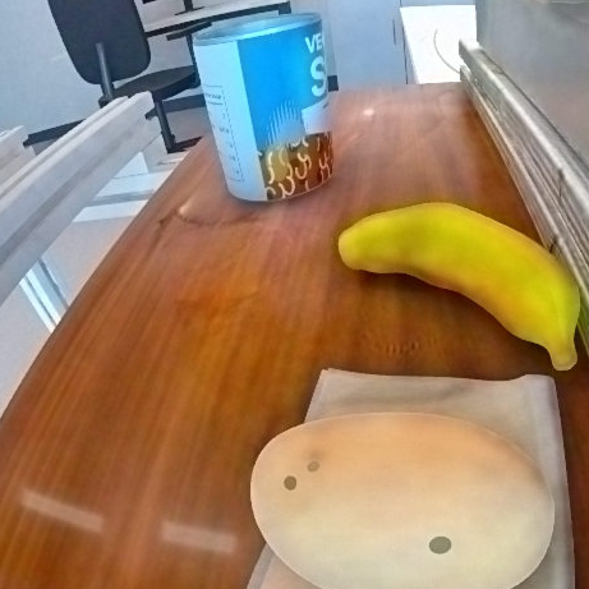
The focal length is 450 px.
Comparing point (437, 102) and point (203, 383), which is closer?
point (203, 383)

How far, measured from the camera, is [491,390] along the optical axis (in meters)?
0.11

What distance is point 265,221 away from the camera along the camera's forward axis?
0.685 feet

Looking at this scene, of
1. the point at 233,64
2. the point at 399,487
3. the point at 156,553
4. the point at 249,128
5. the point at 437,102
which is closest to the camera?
the point at 399,487

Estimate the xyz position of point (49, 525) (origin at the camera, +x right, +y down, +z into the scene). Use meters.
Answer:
(-0.074, 0.068, 0.109)

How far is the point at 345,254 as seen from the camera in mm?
156

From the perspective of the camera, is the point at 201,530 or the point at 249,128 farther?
the point at 249,128

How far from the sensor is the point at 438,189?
7.99 inches

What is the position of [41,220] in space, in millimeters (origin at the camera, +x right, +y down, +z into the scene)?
(-151, -40, 237)

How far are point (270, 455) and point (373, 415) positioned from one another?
0.02 m

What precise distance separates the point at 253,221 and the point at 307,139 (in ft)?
0.15

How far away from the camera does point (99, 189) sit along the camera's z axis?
0.28 m

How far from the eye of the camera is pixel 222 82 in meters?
0.18

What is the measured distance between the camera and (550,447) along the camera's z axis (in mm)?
94

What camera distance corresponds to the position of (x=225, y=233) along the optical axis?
20.8 centimetres

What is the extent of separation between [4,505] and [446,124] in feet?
0.98

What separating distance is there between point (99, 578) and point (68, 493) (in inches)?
1.18
